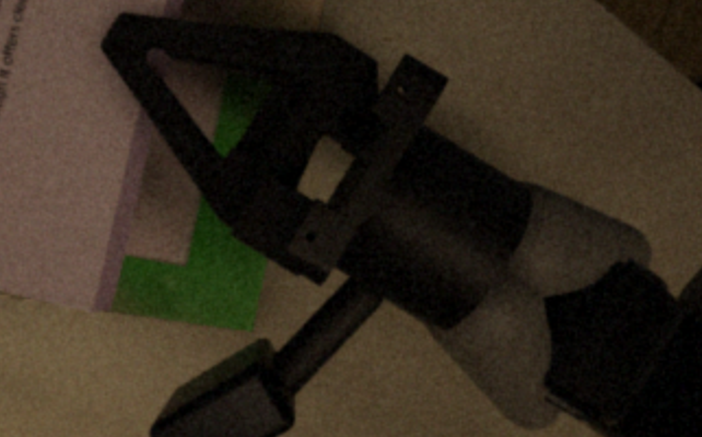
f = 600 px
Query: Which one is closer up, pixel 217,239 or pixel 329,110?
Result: pixel 329,110
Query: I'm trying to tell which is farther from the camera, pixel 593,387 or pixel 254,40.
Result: pixel 593,387
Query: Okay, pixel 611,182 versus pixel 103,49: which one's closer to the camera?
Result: pixel 103,49
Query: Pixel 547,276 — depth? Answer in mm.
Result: 196 millimeters
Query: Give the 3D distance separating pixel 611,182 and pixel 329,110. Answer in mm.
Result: 427 millimeters
